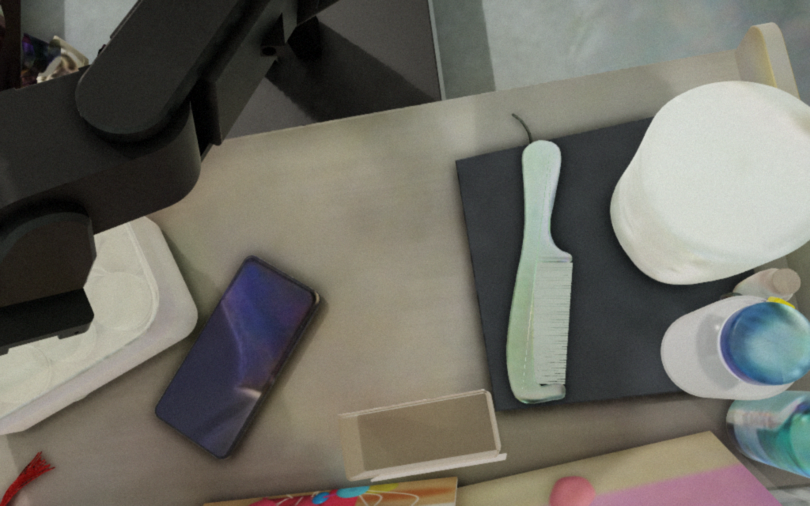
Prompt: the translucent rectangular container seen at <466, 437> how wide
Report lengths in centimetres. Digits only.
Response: 4.9

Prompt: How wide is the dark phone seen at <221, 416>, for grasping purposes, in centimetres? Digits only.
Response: 7.6

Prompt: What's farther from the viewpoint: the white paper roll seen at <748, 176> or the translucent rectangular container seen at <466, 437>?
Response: translucent rectangular container

